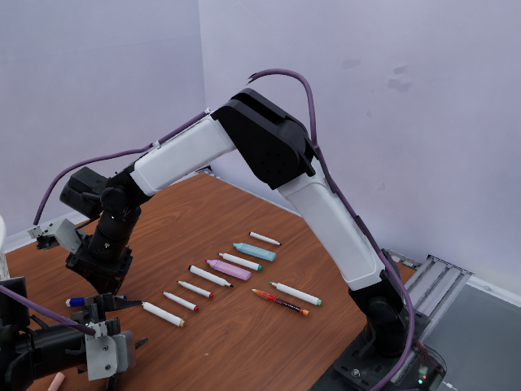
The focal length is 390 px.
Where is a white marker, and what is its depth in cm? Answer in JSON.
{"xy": [157, 309], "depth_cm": 72.2}
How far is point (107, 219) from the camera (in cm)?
63.7
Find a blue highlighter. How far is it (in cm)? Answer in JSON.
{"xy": [248, 249], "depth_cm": 87.7}
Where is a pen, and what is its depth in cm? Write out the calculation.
Position in the image: (285, 305)
Opposite edges: (251, 289), (308, 313)
Size in the image = sqrt((308 - 251)**2 + (313 - 289)**2) = 62 px
True size ~ 12.2 cm
Distance = focal length * true size / size in the image = 390 * 12.2 / 62 = 76.7 cm
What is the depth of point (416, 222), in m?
0.869
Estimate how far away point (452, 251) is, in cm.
83.5
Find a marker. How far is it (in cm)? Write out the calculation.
Position in the image: (292, 292)
Opposite edges: (269, 282), (321, 303)
Size in the image = sqrt((321 - 269)**2 + (303 - 282)**2) = 56 px
True size ~ 11.3 cm
Distance = focal length * true size / size in the image = 390 * 11.3 / 56 = 78.7 cm
